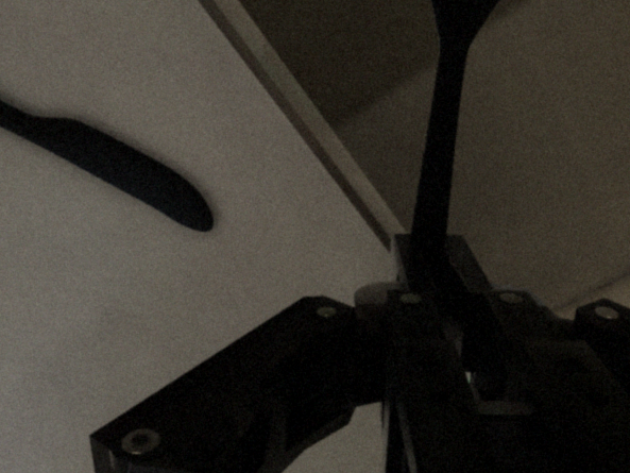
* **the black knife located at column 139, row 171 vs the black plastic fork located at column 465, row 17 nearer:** the black plastic fork
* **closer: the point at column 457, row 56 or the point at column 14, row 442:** the point at column 457, row 56
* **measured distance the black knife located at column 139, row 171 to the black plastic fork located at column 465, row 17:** 0.12 meters
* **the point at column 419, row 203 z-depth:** 0.16 meters
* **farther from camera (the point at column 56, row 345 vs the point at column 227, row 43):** the point at column 56, row 345
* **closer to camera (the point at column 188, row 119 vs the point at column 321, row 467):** the point at column 188, row 119
